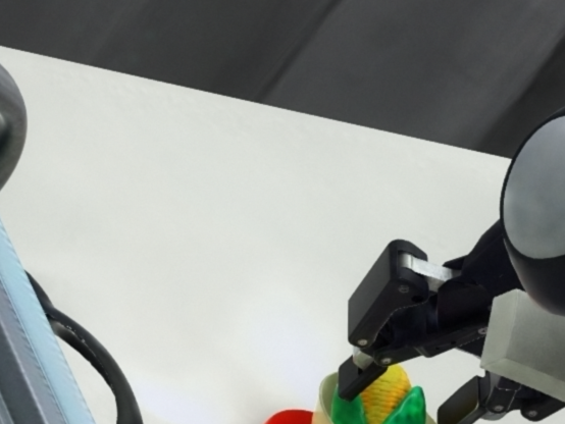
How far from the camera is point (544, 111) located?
2261 mm

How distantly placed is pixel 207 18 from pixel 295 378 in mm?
593

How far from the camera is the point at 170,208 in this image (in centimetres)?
160.8

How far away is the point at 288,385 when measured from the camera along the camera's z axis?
1526 millimetres

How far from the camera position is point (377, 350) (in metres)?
1.411

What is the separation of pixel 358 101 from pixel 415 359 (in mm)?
531

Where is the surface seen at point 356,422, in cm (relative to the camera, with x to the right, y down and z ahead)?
(3.8, 10.9, 144.7)

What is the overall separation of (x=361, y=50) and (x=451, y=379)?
20.66 inches

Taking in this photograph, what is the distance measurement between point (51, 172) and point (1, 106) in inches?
8.99

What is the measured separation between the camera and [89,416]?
39.14 inches

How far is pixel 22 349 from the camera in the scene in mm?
996

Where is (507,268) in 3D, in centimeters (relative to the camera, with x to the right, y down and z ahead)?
(10.8, 2.7, 134.7)

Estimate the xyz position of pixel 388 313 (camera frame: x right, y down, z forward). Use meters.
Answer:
(0.052, 0.050, 1.381)

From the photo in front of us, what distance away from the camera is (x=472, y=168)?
190.1 cm

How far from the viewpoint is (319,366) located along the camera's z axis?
1.563 meters

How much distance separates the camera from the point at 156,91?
1.715 m

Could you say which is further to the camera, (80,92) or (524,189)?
(80,92)

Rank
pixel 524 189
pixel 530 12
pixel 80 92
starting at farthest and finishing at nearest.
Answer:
pixel 530 12 > pixel 80 92 > pixel 524 189

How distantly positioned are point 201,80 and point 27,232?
24.99 inches

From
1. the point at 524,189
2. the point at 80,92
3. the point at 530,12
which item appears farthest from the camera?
the point at 530,12

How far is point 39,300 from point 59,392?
2.87 inches

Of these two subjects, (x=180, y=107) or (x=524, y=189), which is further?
(x=180, y=107)
